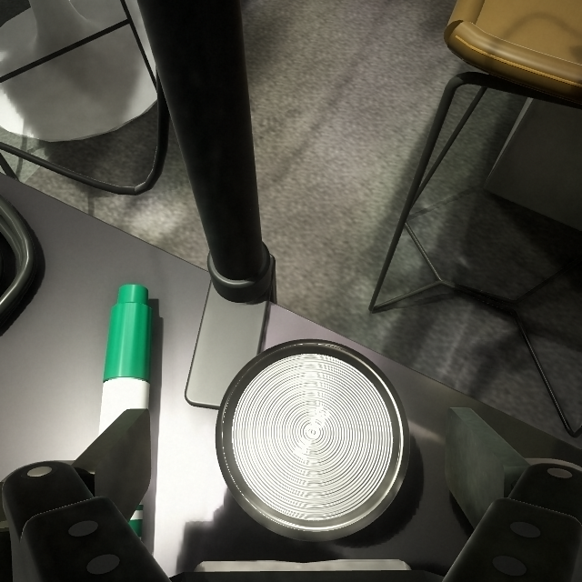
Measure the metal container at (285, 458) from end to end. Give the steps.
True span ≈ 5.5 cm
Opposite edges: (312, 339), (312, 541)
Span in the image = 541 - 339 = 202 px
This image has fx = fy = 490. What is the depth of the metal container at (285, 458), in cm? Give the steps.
Depth = focal length * true span / span in the image = 490 * 5.5 / 202 = 13.3 cm
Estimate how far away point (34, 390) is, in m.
0.214
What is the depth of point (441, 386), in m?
0.216
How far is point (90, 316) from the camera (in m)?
0.229
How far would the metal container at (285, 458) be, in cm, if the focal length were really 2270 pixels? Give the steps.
Depth = focal length * true span / span in the image = 2270 * 5.5 / 202 = 61.8 cm
